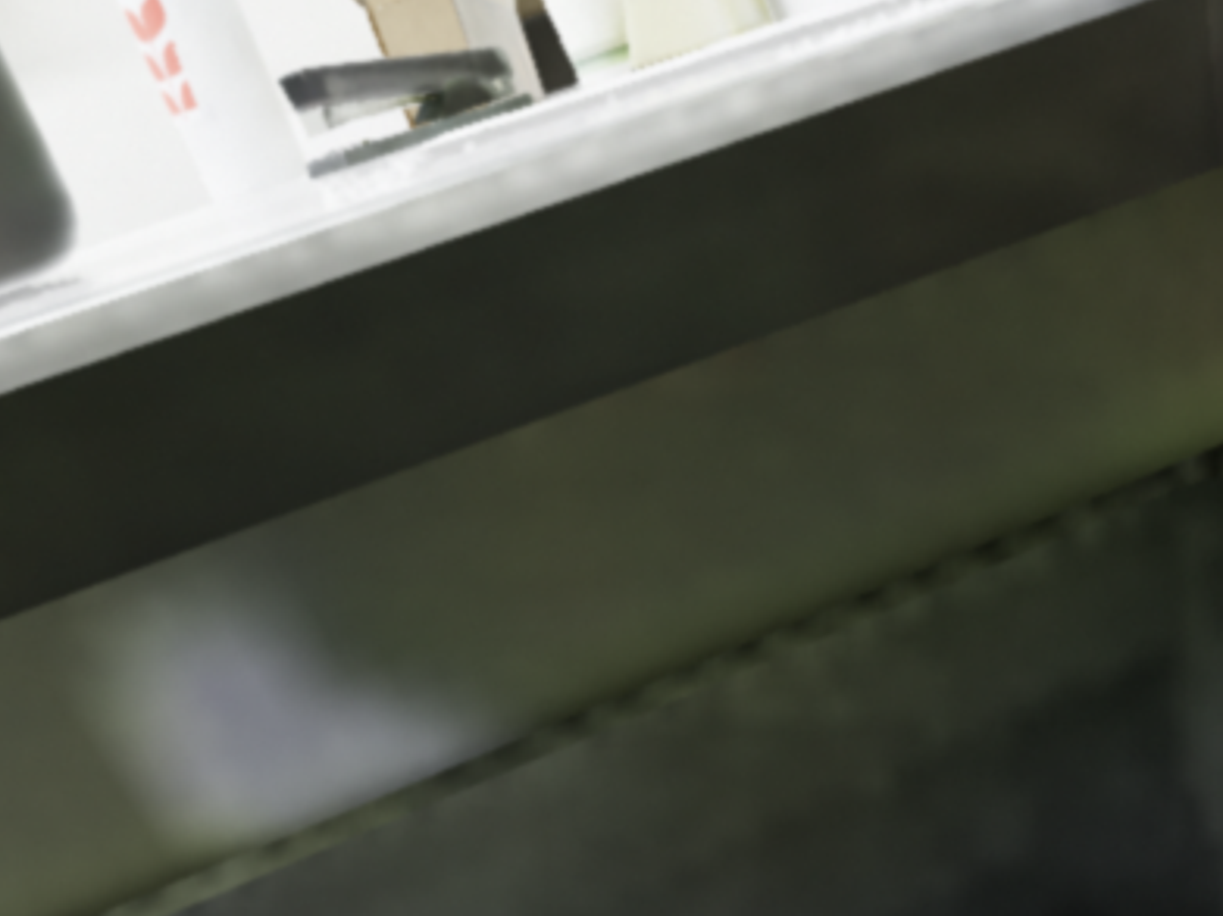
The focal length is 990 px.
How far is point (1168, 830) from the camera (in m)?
0.358
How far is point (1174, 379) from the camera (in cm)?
32.4
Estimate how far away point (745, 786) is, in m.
0.306
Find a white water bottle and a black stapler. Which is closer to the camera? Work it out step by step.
White water bottle: pixel (195, 48), depth: about 84.1 cm
Black stapler: pixel (473, 79), depth: about 64.7 cm
Compare the depths: 64.7 < 84.1
Answer: black stapler
